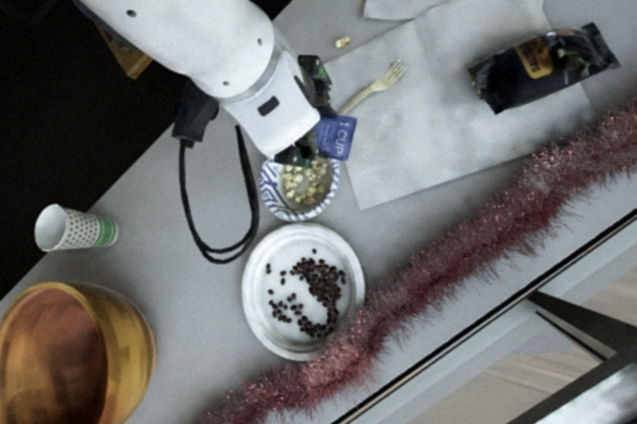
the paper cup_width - 0.074 m
